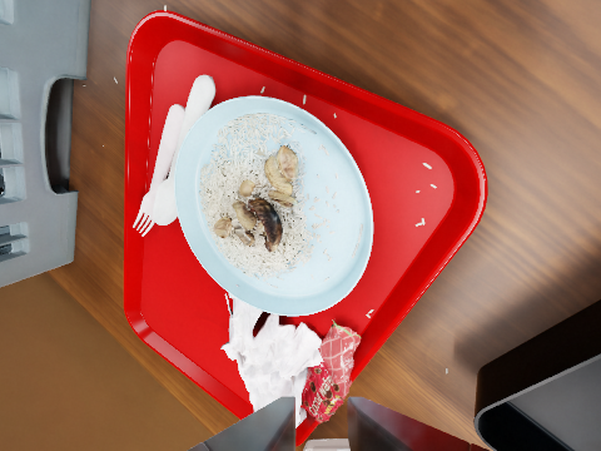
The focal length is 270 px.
How do the red snack wrapper at x=337, y=348 and pixel x=441, y=274 compare, which is closer to the camera? Pixel x=441, y=274.
Order the brown food scrap at x=264, y=208 and pixel x=174, y=264 by distance to the camera: which is closest? The brown food scrap at x=264, y=208.
what's the real distance the white crumpled napkin at x=294, y=350 to the brown food scrap at x=264, y=208 About 5.8 inches.
Compute the norm of the vector from pixel x=521, y=114 to the red snack wrapper at x=337, y=348. About 8.7 inches.
